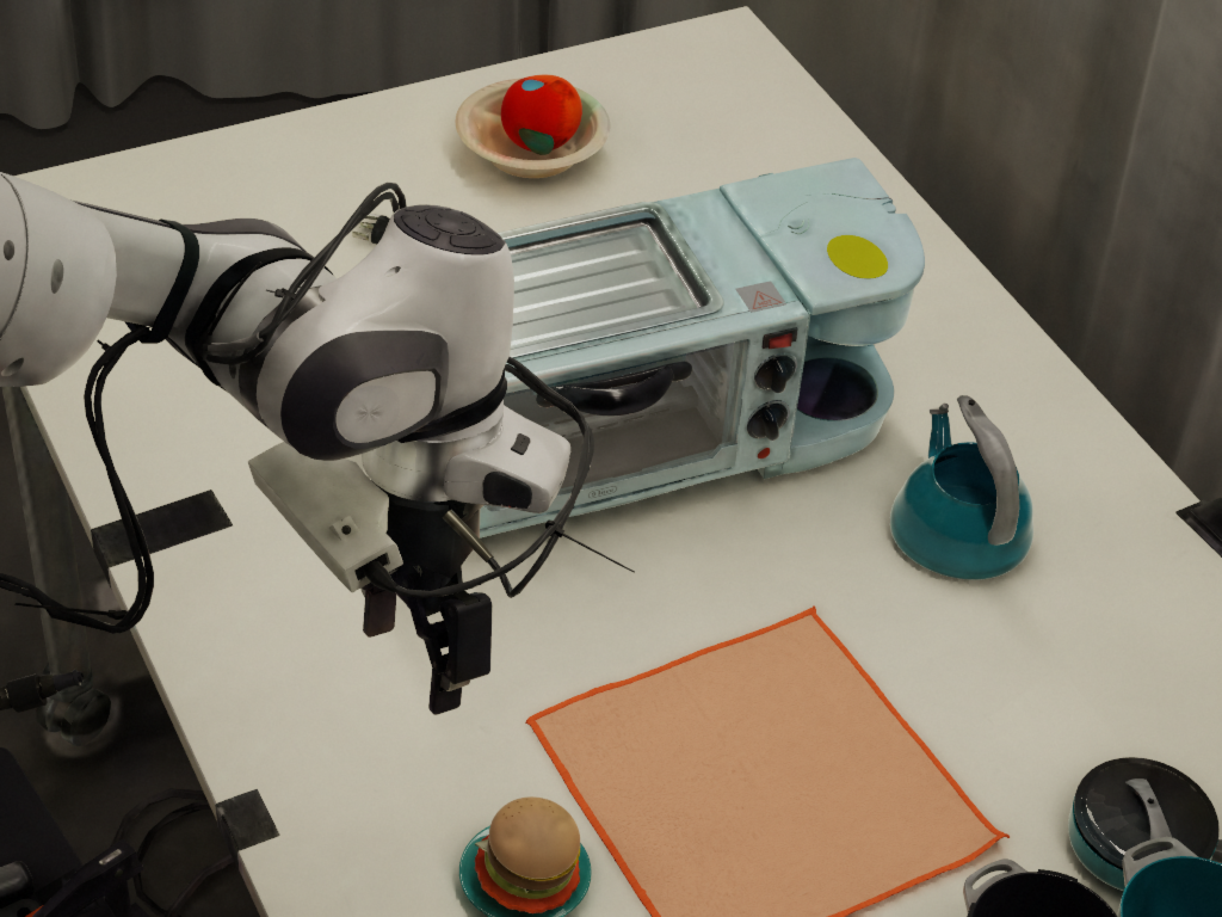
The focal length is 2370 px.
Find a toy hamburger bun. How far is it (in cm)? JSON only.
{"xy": [522, 825], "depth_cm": 173.9}
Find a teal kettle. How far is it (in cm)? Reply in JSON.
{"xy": [981, 511], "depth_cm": 201.3}
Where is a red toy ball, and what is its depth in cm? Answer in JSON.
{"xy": [549, 117], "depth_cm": 240.7}
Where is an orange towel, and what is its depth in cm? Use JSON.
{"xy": [698, 813], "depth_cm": 184.6}
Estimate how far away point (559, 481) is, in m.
1.499
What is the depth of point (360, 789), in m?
1.848
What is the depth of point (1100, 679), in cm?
197.1
